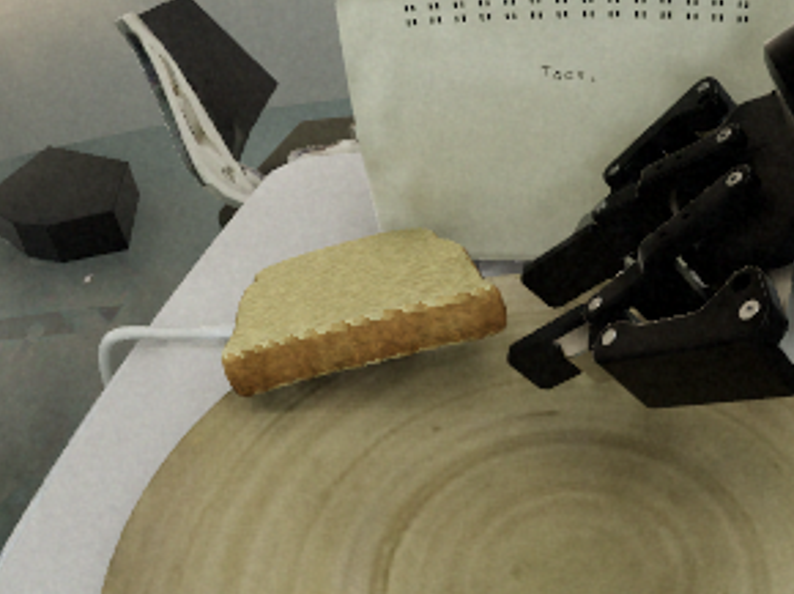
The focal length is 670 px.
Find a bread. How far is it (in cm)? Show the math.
Location: (414, 272)
Endpoints: (230, 335), (481, 273)
Size in the image = √((481 − 230)² + (335 − 273)²) = 259 px
Physical size ≈ 10.5 cm
Distance = focal length × physical size / size in the image = 670 × 10.5 / 259 = 27.2 cm
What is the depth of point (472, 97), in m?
0.300
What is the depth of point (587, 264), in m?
0.247
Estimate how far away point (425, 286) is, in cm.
25.8
